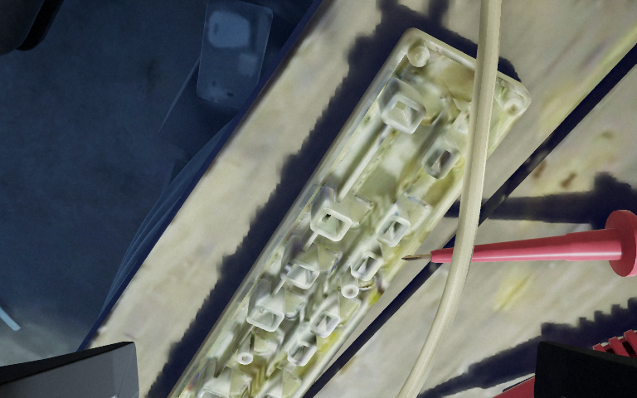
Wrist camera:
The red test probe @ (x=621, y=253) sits 29.1 centimeters from the camera.
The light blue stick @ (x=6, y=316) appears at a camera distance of 124.4 centimeters.
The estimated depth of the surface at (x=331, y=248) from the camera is 31.1 centimeters.
